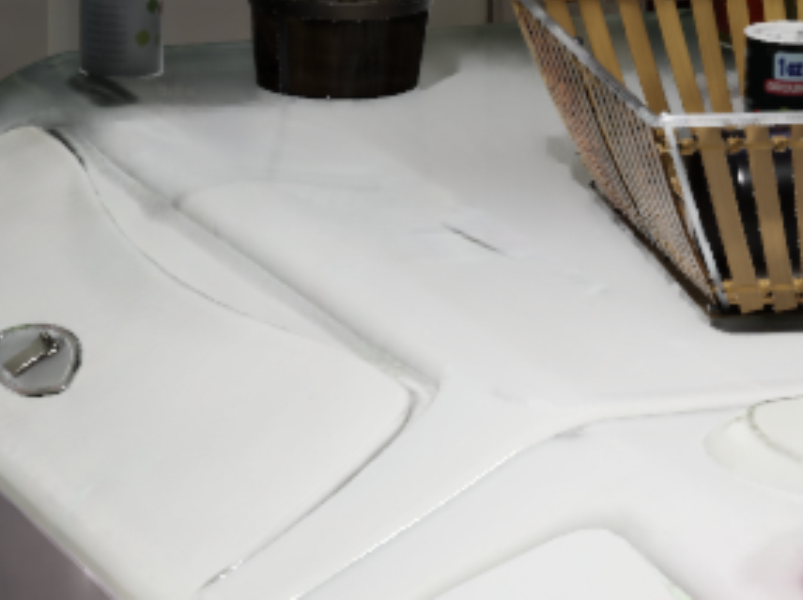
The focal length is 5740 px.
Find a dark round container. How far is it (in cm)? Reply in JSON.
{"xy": [305, 54], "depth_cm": 272.3}
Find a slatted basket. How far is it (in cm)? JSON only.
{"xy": [657, 184], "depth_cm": 231.5}
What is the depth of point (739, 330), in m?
2.326
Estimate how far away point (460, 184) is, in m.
2.566
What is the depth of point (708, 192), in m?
2.323
